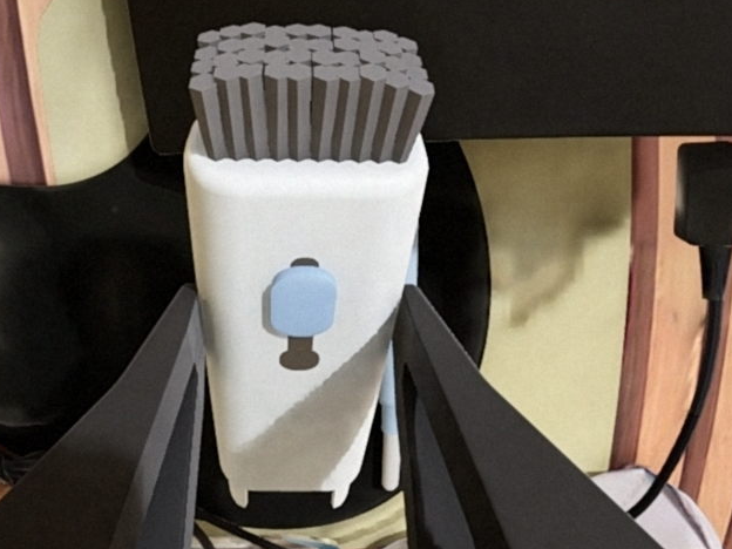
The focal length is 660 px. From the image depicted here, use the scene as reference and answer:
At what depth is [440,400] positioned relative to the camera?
9.5 cm

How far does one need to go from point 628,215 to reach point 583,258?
2.3 cm

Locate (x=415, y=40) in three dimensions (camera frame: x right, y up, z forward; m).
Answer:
(0.012, 0.051, 0.138)

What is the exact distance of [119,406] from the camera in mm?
85

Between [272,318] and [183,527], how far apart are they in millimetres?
41

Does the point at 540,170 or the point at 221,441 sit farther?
the point at 540,170

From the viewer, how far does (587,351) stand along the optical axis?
0.24m

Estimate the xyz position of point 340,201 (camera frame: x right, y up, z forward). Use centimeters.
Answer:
(-0.4, 1.1, 9.6)

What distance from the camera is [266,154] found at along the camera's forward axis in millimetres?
95

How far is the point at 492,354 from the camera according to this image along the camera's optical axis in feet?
0.77

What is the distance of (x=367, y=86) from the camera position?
0.283 feet

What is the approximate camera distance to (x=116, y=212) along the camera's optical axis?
20.3 cm

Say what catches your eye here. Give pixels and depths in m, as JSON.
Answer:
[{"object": "black cable", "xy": [719, 217], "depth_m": 0.133}, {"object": "white cleaning brush", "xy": [304, 299], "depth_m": 0.108}]

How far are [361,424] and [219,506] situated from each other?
0.13 m

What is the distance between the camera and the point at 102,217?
20.3 cm

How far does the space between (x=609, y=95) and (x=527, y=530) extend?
0.09m

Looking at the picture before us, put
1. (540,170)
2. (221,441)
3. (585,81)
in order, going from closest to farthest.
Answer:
(585,81) → (221,441) → (540,170)

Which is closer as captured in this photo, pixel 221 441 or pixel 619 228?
pixel 221 441
